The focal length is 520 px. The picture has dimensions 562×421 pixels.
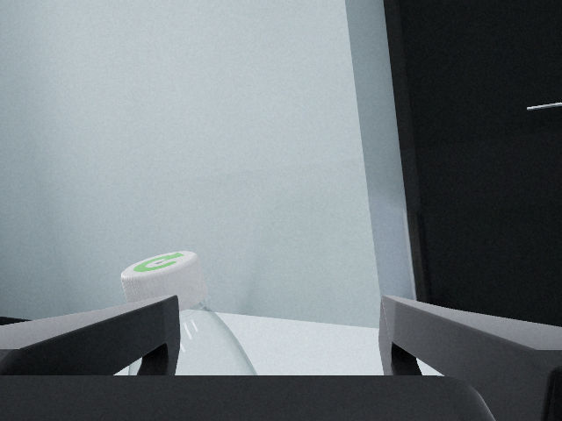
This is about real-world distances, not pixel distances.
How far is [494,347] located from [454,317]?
2.0 cm

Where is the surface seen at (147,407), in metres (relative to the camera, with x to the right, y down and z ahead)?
(-0.013, 0.019, 0.051)

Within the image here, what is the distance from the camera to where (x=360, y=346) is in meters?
0.68

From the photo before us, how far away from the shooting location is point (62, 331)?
72mm

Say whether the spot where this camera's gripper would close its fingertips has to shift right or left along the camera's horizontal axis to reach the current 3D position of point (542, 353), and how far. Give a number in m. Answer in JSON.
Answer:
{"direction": "right", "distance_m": 0.030}

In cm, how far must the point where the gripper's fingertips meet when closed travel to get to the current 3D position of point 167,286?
7.3

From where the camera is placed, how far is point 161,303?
0.11 meters

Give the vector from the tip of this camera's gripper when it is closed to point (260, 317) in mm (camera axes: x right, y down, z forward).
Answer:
(-34, 149, 727)

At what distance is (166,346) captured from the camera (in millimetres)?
121

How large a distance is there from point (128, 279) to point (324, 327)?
60.8 cm

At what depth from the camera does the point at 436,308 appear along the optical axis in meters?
0.10

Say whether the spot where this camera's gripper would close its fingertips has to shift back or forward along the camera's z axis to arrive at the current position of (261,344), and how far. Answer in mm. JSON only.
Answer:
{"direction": "forward", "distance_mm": 606}

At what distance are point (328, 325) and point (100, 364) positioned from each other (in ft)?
2.36

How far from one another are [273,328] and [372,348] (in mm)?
183

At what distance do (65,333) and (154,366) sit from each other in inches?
2.09

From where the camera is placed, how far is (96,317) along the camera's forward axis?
0.09 metres

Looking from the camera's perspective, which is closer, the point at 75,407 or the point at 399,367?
the point at 75,407

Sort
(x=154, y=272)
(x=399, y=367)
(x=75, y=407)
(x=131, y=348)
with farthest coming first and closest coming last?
1. (x=154, y=272)
2. (x=399, y=367)
3. (x=131, y=348)
4. (x=75, y=407)

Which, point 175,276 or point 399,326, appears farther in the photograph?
point 175,276

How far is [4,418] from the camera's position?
50 millimetres

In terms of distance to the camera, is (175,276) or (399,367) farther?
(175,276)

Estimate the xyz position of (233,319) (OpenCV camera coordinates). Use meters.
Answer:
(-0.080, 0.182, 0.873)

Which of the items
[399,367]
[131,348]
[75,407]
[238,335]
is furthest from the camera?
[238,335]

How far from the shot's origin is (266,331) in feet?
2.59

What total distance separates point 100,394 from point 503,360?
0.159ft

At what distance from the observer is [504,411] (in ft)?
0.22

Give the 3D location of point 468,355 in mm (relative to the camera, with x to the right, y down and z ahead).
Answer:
(28, 21, 77)
